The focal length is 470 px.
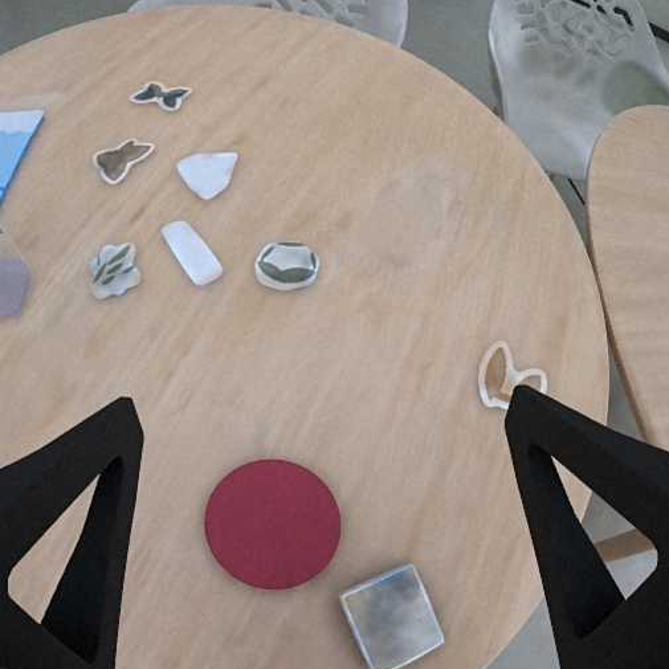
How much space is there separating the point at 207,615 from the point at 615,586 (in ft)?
0.872

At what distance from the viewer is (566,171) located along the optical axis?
0.978m

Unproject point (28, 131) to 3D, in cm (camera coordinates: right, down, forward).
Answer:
(-35.0, -21.7, 42.2)

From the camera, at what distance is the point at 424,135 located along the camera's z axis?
486 millimetres

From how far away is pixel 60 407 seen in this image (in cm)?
31.3

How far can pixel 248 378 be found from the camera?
344 mm

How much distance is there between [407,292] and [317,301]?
7.7 cm

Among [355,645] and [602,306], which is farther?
[602,306]

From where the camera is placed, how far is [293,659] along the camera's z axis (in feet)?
0.855

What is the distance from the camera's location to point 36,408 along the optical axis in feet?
1.015

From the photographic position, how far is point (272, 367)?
0.350m

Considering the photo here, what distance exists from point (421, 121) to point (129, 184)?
0.330m

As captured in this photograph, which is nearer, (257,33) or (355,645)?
(355,645)

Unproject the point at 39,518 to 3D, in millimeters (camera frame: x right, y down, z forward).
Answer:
(-48, 32, 64)

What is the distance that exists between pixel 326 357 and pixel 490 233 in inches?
8.14

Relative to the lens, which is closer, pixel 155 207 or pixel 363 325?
pixel 363 325

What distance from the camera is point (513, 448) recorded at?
11.2 cm
